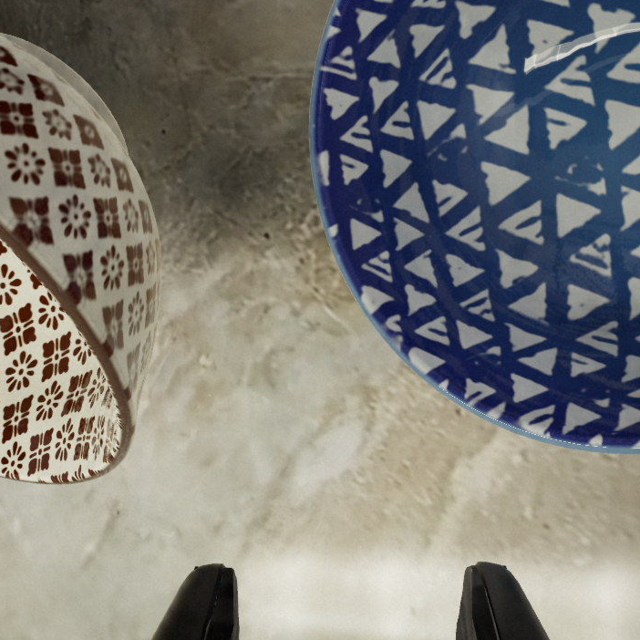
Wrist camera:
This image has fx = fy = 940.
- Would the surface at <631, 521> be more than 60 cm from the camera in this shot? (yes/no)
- No
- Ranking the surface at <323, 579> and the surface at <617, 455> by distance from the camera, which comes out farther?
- The surface at <323, 579> is farther.
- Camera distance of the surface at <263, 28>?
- Around 27.6 cm.
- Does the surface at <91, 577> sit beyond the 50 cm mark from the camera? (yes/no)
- No
